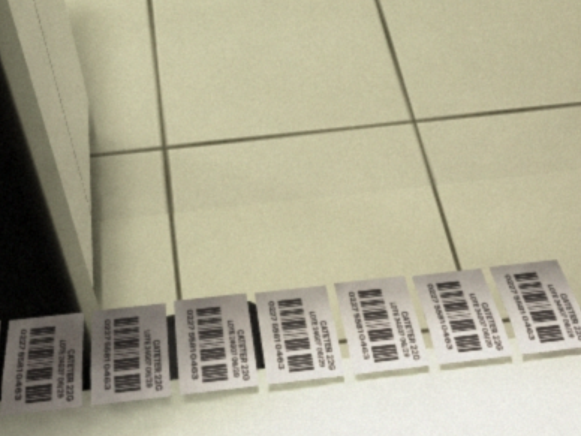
Depth estimate for the point at <388, 238>, please. Answer: 1.696 metres
How far does the camera sit from the point at <500, 411>? Answer: 0.251 metres
I want to know how far the point at <35, 179> is from the camera. Answer: 0.712 metres
